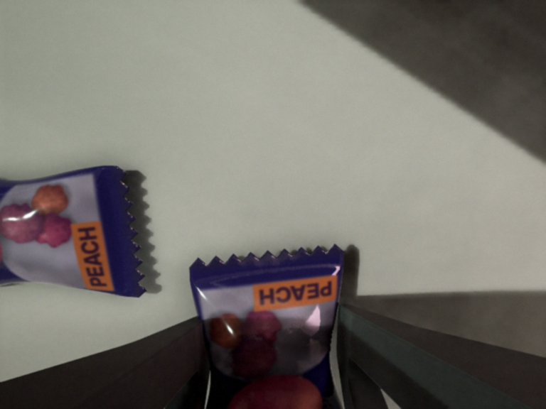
At what distance from the camera does the candy packet near (262, 304) appear? Measure in millimeters.
Answer: 87 mm
Tell me how far into the scene the surface at (509, 23) sits, measured from the camera. Measure in millimeters.
Answer: 97 mm
So how far away from us is the surface at (516, 74) in this picture? Measure in millimeters.
Answer: 99 mm
Q: distance between the surface at (392, 192) and the candy packet near (262, 304)? Measure in millimeters.
Answer: 47 mm
Depth of the surface at (406, 369) from the viewer? Measure in millimeters.
Answer: 52 mm
